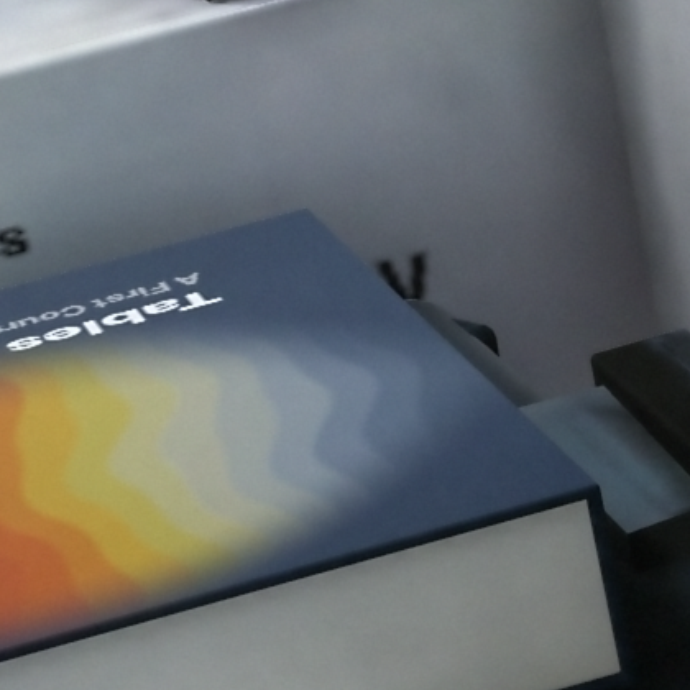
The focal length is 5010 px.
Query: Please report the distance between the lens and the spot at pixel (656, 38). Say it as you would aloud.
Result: One hundred eighteen centimetres
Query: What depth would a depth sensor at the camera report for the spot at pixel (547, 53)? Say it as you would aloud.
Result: One hundred twenty-five centimetres
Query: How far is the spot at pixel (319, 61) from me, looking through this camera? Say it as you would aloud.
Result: One hundred twenty-four centimetres
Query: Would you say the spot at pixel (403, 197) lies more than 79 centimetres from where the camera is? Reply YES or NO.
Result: YES
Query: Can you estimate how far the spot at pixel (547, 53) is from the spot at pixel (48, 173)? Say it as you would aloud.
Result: Thirteen centimetres
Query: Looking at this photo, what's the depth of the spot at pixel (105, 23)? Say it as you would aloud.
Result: One hundred twenty-four centimetres
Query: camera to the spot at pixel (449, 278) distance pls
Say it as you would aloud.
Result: One hundred twenty-six centimetres
